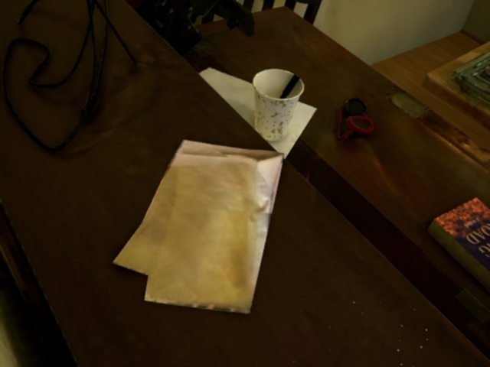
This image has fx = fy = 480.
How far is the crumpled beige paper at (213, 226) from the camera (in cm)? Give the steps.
Actual size ≈ 11.0 cm
Edges: (147, 211), (266, 238)
Size in pixels = sqrt((266 - 147)^2 + (238 - 211)^2) = 122 px
Depth = focal length * actual size / size in pixels = 480 * 11.0 / 122 = 43.3 cm
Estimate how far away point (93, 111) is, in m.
0.519
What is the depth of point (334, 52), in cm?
113.7
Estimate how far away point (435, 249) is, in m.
0.748
